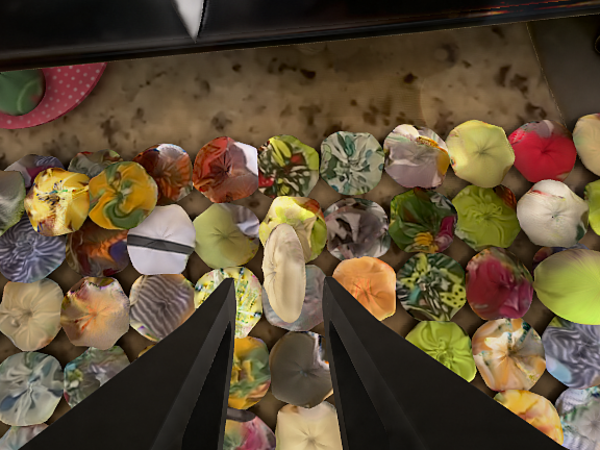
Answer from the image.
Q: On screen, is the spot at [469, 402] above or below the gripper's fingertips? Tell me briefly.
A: In the camera image, the spot at [469, 402] is below the gripper's fingertips.
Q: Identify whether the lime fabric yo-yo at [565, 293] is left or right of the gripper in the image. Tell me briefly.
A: Right, I think.
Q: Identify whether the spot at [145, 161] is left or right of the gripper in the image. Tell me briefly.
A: Left, I think.
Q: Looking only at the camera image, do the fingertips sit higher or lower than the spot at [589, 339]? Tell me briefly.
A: In the camera image, the fingertips appear higher than the spot at [589, 339].
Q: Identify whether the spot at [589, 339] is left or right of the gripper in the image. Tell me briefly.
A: Right, I think.
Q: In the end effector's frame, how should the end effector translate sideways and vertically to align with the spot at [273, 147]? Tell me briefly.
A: Move the gripper 0.2 cm left and 2.5 cm up.
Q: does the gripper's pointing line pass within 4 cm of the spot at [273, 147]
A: Yes
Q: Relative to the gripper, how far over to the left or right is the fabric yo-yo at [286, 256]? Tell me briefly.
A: 0.4 cm right, approximately.
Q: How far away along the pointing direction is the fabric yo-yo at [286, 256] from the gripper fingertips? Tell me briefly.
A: Roughly 2.6 cm.
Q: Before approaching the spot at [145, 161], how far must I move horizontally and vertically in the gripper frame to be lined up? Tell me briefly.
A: It's 7.1 cm left and 1.8 cm up.
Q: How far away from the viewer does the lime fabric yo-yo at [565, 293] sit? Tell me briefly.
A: Roughly 14.4 cm.
